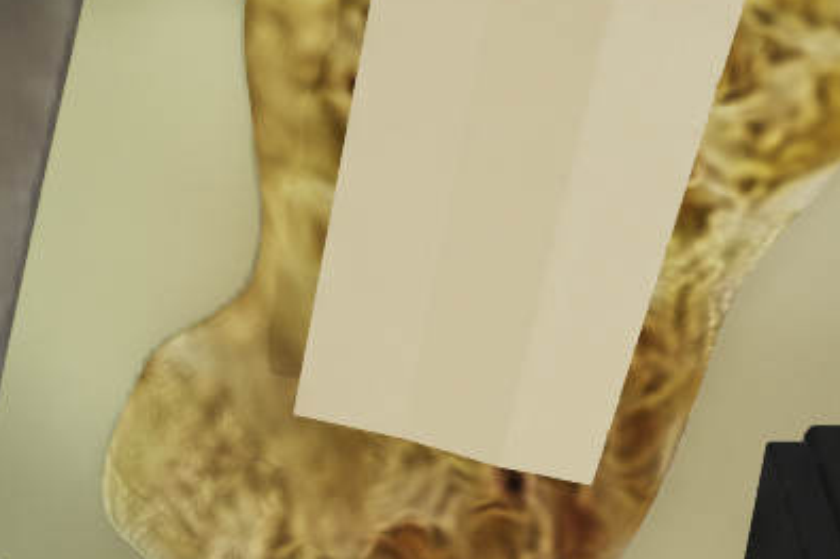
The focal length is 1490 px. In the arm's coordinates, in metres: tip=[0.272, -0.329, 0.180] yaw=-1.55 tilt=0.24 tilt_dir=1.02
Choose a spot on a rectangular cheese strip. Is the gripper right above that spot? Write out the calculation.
Rectangular cheese strip: pixel (496, 215)
Going straight down, the gripper lands at: (480, 136)
Error right in the image ≈ 0.003 m
Error up in the image ≈ -0.012 m
Image right, in the arm's axes = (cos(yaw), sin(yaw)) = (cos(-1.55), sin(-1.55)) = (0.021, -1.000)
Image up, in the arm's axes = (-sin(yaw), cos(yaw)) = (1.000, 0.021)
Move = error right × image right + error up × image up = 0.003 × (0.021, -1.000) + (-0.012) × (1.000, 0.021) = (-0.012, -0.003) m
New position = tip + move = (0.272, -0.329) + (-0.012, -0.003) = (0.260, -0.332) m
Distance to move = √((-0.012)² + (-0.003)²) = 0.012 m
Lined up (within 0.02 m)? 0.012 < 0.02, so yes
